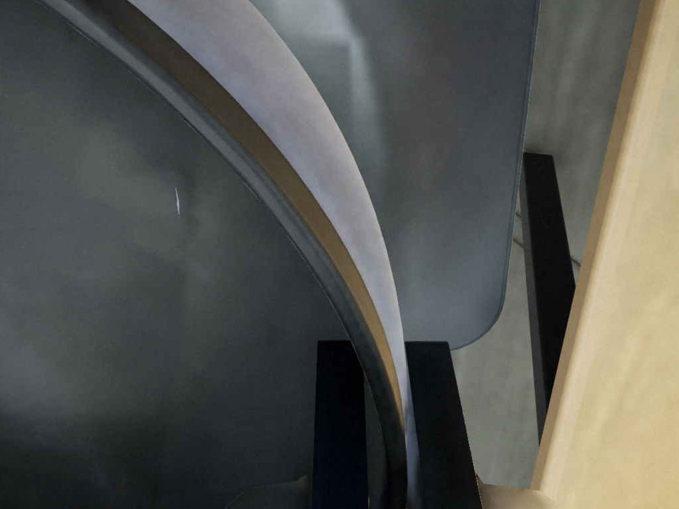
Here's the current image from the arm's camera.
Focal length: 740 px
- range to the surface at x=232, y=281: 6.8 inches
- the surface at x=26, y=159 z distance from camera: 6.5 inches
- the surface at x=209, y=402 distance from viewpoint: 7.3 inches
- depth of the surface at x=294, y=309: 6.6 inches
